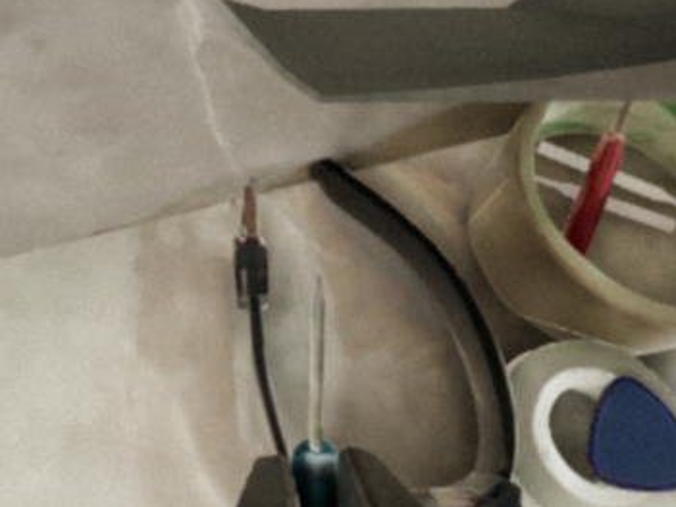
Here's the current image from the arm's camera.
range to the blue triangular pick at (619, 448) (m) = 0.202
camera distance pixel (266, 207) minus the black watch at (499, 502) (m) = 0.055
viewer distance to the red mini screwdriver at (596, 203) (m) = 0.214
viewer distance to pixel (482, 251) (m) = 0.227
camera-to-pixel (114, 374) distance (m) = 0.212
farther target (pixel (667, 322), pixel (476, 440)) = pixel (476, 440)
